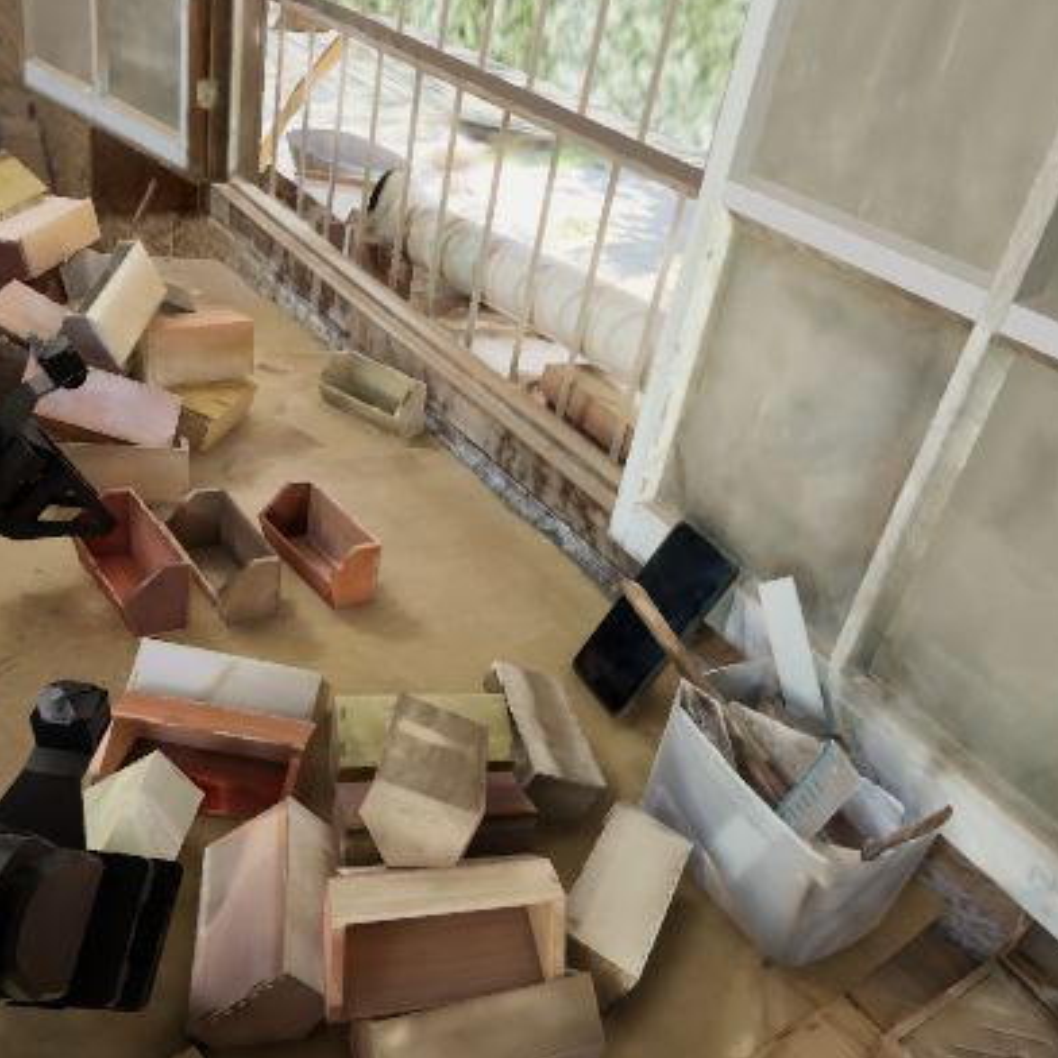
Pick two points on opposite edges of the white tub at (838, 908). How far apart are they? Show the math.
Physical size ≈ 18.5 cm
Edges: (647, 778), (887, 906)
Size in pixels = √((887 − 647)² + (906 − 778)²) = 272 px
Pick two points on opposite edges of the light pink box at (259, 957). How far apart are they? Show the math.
Physical size ≈ 12.9 cm
Edges: (254, 1044), (268, 809)
Size in pixels = √((268 − 254)² + (1044 − 809)²) = 235 px
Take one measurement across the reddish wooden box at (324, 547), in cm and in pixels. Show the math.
Physical size ≈ 6.9 cm
Edges: (298, 574), (354, 518)
Size in pixels = √((354 − 298)² + (574 − 518)²) = 79 px
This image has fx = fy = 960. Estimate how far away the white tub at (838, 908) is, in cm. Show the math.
Distance from the camera = focal length × physical size ÷ size in pixels = 960 × 18.5 ÷ 272 = 65.3 cm
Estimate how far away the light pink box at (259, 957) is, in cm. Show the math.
Distance from the camera = focal length × physical size ÷ size in pixels = 960 × 12.9 ÷ 235 = 52.7 cm
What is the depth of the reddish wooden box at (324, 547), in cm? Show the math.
Distance from the camera = focal length × physical size ÷ size in pixels = 960 × 6.9 ÷ 79 = 83.8 cm
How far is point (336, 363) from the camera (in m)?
1.156
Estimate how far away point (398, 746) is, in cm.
56.2
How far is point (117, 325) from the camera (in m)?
0.900
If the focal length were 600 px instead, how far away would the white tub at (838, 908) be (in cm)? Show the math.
Distance from the camera = focal length × physical size ÷ size in pixels = 600 × 18.5 ÷ 272 = 40.8 cm
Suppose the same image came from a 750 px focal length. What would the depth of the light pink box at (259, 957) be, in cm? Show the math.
Distance from the camera = focal length × physical size ÷ size in pixels = 750 × 12.9 ÷ 235 = 41.2 cm
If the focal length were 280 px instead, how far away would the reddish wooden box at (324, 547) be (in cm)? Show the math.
Distance from the camera = focal length × physical size ÷ size in pixels = 280 × 6.9 ÷ 79 = 24.5 cm
